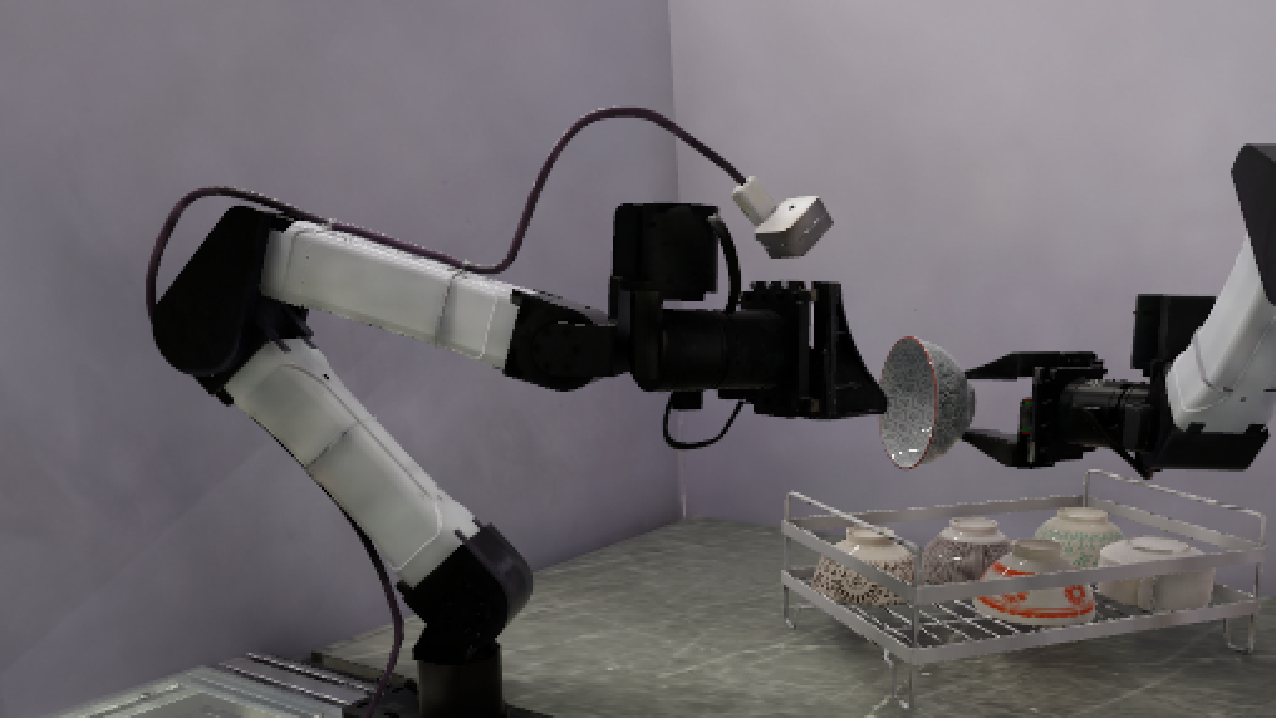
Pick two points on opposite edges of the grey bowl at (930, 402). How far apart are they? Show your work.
True size ≈ 10.3 cm
Edge pixels: (926, 342), (926, 463)
Size in the image = 463 − 342 = 121 px
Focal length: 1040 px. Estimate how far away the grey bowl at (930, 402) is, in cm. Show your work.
Distance from the camera = focal length × true size / size in the image = 1040 × 10.3 / 121 = 88.5 cm
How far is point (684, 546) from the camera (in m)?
1.416
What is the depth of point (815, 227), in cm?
75.0
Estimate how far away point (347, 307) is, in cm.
72.3
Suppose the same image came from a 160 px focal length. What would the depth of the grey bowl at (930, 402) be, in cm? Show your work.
Distance from the camera = focal length × true size / size in the image = 160 × 10.3 / 121 = 13.6 cm
